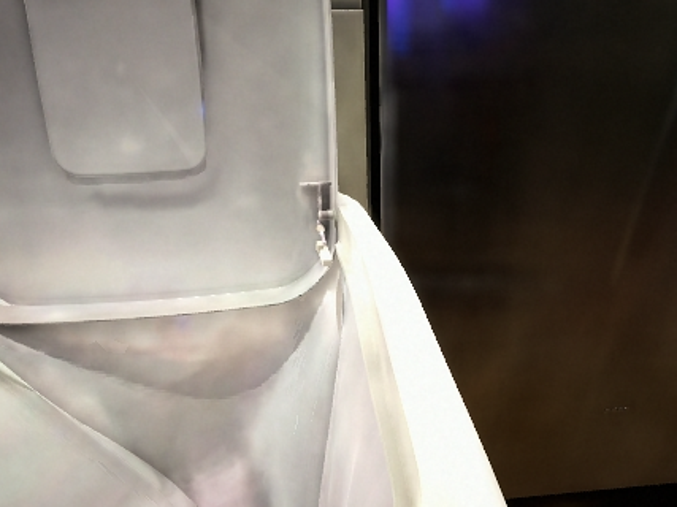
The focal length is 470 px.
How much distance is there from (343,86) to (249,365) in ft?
0.839

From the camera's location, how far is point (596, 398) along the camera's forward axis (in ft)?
1.926

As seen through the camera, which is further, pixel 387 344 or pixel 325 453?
pixel 325 453

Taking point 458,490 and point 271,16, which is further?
point 271,16

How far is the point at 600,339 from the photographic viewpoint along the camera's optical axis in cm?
55.2

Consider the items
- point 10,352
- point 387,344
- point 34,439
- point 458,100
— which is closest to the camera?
point 387,344

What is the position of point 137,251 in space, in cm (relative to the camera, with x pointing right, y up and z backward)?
(-13.8, 0.2, -32.8)

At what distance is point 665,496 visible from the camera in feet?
2.444

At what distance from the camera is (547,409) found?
58.9 cm

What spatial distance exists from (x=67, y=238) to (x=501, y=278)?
0.409m

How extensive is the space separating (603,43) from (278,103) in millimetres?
314

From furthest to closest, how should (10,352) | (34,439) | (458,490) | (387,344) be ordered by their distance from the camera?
(10,352) > (34,439) > (387,344) > (458,490)

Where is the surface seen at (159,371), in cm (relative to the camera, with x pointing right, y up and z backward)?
(-12.8, -8.5, -34.3)

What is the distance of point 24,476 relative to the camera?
0.907 ft

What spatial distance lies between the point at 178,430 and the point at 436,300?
29.4 cm

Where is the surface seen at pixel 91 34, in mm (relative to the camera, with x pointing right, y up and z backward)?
(-152, 136, -296)

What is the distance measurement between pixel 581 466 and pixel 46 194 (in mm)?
693

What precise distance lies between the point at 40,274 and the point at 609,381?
2.006 ft

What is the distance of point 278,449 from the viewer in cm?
34.7

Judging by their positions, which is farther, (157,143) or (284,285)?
(284,285)

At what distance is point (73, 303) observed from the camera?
0.330m

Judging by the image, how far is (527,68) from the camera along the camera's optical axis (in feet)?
1.403

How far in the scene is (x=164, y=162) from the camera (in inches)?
12.44
